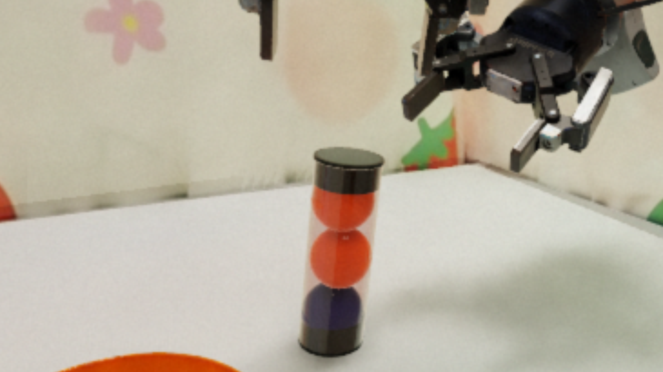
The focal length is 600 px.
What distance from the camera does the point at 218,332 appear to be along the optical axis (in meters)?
0.456

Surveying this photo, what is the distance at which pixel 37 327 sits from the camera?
459 millimetres

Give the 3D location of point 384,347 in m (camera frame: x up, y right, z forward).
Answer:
(-0.114, 0.041, 0.441)

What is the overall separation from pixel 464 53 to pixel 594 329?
25.1cm

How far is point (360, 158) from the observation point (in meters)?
0.402

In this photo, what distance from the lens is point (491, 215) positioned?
722mm

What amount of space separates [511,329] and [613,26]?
0.853 feet

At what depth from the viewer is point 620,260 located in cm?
60.8

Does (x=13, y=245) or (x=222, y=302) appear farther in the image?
(x=13, y=245)

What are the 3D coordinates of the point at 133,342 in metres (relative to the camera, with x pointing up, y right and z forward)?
(-0.100, -0.122, 0.444)

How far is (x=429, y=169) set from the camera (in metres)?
0.898

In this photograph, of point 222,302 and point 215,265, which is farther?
point 215,265

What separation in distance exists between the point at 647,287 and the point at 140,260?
1.517 ft

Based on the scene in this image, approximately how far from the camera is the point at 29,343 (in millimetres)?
441

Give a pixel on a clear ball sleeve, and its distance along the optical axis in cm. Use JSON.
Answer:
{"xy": [327, 282], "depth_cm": 41.2}

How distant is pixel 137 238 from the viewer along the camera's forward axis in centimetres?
60.3

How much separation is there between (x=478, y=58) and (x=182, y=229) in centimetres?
34.0

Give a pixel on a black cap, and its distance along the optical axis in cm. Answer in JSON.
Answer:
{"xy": [333, 160], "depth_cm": 39.3}
